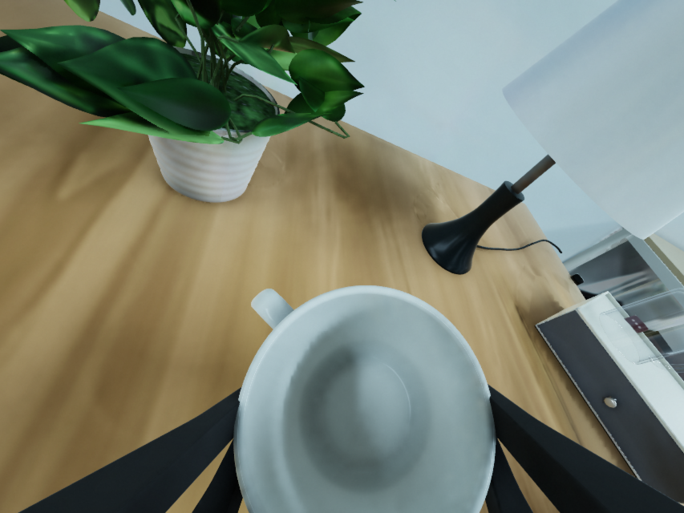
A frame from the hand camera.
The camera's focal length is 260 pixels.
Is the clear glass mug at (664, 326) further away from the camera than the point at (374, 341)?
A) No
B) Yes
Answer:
B) Yes
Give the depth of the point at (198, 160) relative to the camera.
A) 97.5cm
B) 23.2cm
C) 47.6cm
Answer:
B) 23.2cm
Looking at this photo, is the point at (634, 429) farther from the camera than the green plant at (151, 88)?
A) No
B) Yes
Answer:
B) Yes
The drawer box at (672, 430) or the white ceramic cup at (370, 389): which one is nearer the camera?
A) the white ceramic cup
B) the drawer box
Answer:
A) the white ceramic cup
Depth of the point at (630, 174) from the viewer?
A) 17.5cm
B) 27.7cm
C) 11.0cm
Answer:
A) 17.5cm
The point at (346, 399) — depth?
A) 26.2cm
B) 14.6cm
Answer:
B) 14.6cm
